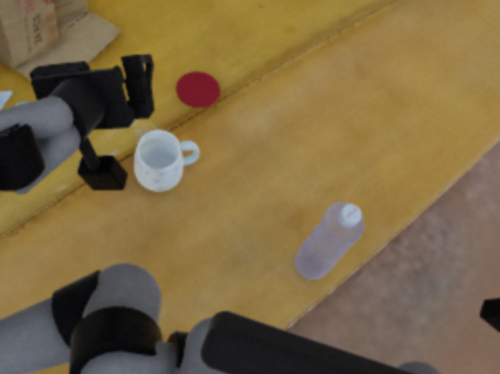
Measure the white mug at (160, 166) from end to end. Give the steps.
Real span ≈ 10.8 cm
Opposite edges: (152, 190), (173, 135)
Apparent span = sqrt((173 - 152)^2 + (190 - 135)^2) = 59 px
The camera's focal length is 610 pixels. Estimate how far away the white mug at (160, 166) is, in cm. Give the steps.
Distance = focal length * real span / apparent span = 610 * 10.8 / 59 = 111.7 cm
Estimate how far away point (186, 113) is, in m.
1.188
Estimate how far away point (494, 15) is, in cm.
147.3
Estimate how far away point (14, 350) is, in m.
0.656
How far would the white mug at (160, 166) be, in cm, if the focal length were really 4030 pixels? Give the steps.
Distance = focal length * real span / apparent span = 4030 * 10.8 / 59 = 737.7 cm
